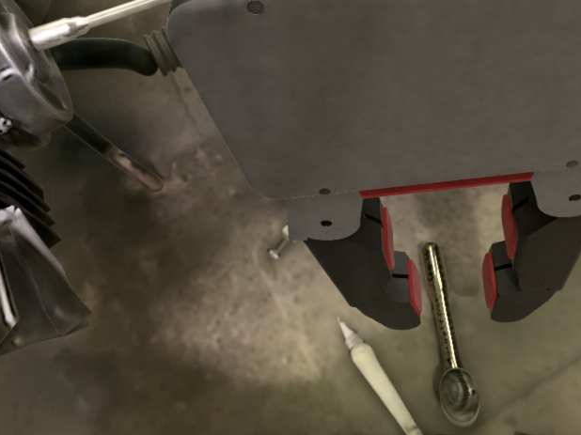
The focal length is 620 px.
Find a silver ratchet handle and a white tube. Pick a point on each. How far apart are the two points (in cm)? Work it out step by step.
Silver ratchet handle: at (466, 409), depth ≈ 45.9 cm
White tube: at (375, 372), depth ≈ 49.2 cm
Difference across the image ≈ 6.9 cm
Depth difference = 49.2 - 45.9 = 3.3 cm
Distance = √(difference across the image² + depth difference²) = √(6.9² + 3.3²) = 7.6 cm
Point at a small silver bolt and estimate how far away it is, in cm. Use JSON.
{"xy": [274, 251], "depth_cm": 57.0}
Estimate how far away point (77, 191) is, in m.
0.68
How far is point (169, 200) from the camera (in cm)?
64.4
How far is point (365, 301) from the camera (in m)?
0.40
